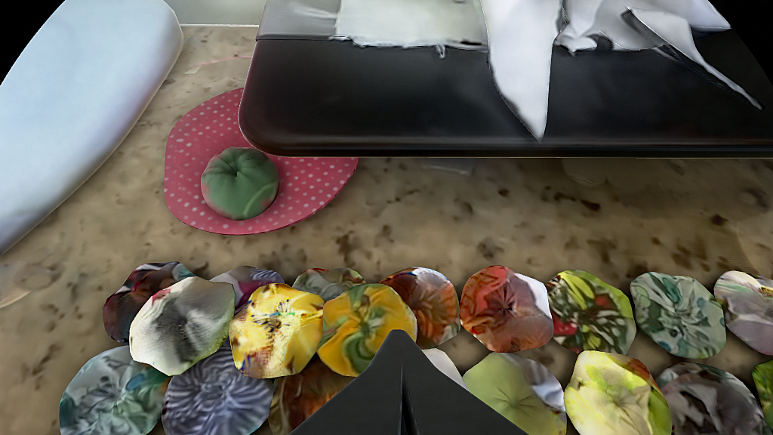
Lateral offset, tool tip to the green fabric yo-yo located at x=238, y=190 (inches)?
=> From here, 2.7 in left.
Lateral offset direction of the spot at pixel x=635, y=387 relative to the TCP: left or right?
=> Right, I think.
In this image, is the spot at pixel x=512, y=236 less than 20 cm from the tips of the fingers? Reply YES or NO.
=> YES.
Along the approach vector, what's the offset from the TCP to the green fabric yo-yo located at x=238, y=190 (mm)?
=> Looks like 78 mm.
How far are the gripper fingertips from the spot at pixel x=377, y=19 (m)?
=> Around 0.128 m to the spot at pixel x=377, y=19.
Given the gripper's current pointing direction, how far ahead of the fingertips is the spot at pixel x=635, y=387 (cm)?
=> Approx. 1.6 cm.
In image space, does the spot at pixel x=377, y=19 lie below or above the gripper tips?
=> The spot at pixel x=377, y=19 appears above the gripper tips in the photo.
